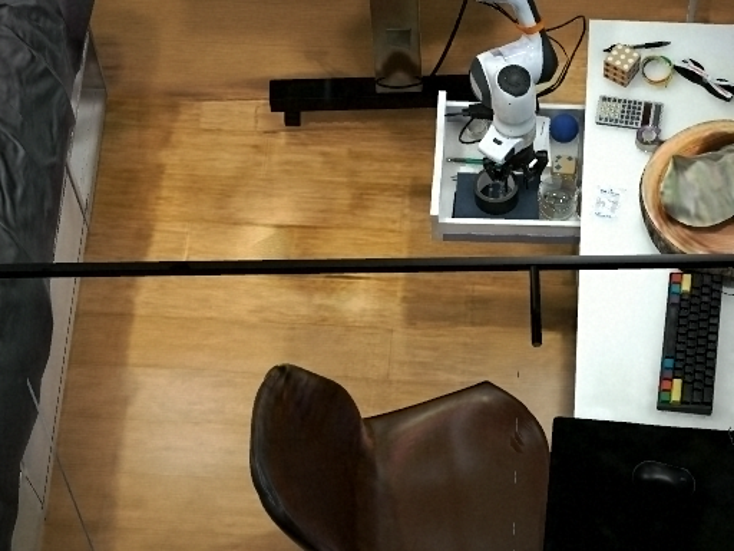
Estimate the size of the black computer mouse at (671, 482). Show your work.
Real size ≈ 11.8 cm
Endpoints: (632, 472), (695, 488)
Apparent size = √((695 - 632)² + (488 - 472)²) = 65 px
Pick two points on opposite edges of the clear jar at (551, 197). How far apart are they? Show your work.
Real size ≈ 8.4 cm
Endpoints: (537, 197), (577, 197)
Apparent size = 577 - 537 = 40 px
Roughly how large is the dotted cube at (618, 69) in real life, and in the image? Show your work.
Real size ≈ 7.5 cm
Endpoints: (613, 81), (629, 49)
Apparent size = √((629 - 613)² + (81 - 49)²) = 36 px
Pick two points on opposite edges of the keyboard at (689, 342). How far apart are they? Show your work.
Real size ≈ 10.2 cm
Endpoints: (663, 340), (718, 345)
Apparent size = √((718 - 663)² + (345 - 340)²) = 55 px
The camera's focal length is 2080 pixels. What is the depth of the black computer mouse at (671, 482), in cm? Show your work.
Distance = focal length · real size / apparent size = 2080 · 11.8 / 65 = 377.6 cm
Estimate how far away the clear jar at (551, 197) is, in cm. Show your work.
Distance = focal length · real size / apparent size = 2080 · 8.4 / 40 = 436.8 cm
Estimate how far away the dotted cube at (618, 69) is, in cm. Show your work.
Distance = focal length · real size / apparent size = 2080 · 7.5 / 36 = 433.3 cm
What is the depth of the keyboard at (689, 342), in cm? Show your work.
Distance = focal length · real size / apparent size = 2080 · 10.2 / 55 = 385.7 cm
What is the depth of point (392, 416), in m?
4.221
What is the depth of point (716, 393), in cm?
391.4
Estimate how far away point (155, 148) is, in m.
5.185
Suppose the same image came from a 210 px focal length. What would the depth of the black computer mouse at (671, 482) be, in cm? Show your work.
Distance = focal length · real size / apparent size = 210 · 11.8 / 65 = 38.1 cm
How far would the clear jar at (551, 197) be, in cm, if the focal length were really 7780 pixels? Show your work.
Distance = focal length · real size / apparent size = 7780 · 8.4 / 40 = 1633.8 cm
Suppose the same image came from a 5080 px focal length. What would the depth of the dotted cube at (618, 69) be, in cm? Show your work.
Distance = focal length · real size / apparent size = 5080 · 7.5 / 36 = 1058.3 cm
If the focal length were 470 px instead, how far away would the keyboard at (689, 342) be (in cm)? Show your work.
Distance = focal length · real size / apparent size = 470 · 10.2 / 55 = 87.2 cm
